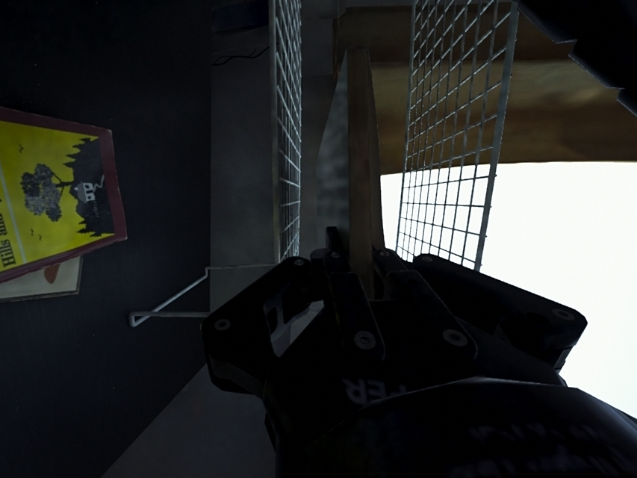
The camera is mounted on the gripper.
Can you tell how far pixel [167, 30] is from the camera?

About 14.5 in.

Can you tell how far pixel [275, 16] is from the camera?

About 8.7 in.

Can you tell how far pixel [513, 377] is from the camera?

About 3.0 in.

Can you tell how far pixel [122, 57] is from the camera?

About 11.1 in.

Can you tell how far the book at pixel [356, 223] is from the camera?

About 5.1 in.

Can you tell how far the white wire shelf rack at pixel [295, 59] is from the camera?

About 14.8 in.

